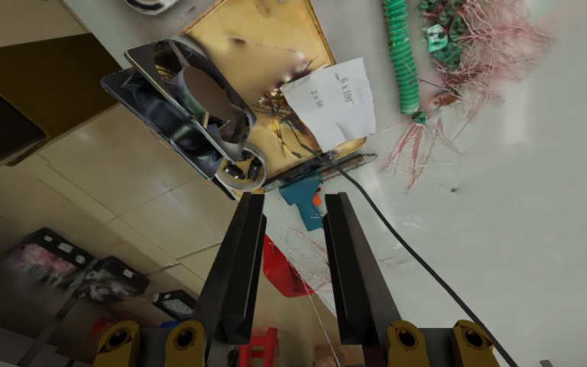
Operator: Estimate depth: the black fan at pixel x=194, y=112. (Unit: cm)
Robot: 22.8
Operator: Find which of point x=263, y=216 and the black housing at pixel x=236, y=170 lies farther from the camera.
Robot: black housing at pixel x=236, y=170
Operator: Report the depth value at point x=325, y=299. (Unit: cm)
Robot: 74.8
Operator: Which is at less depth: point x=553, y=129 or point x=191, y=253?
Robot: point x=553, y=129
